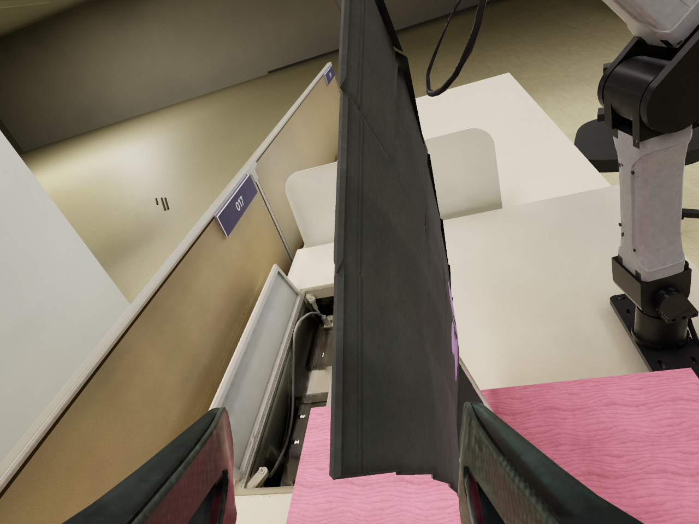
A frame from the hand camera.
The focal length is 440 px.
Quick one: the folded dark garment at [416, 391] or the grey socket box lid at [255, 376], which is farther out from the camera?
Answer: The grey socket box lid.
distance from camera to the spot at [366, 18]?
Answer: 22.1 cm.
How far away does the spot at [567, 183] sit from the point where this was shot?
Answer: 116.8 cm.
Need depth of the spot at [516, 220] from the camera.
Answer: 104.8 cm.
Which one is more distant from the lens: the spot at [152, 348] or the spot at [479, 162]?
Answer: The spot at [479, 162].
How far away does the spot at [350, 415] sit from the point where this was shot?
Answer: 15.0 cm.
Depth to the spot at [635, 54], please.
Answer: 47.5 cm.
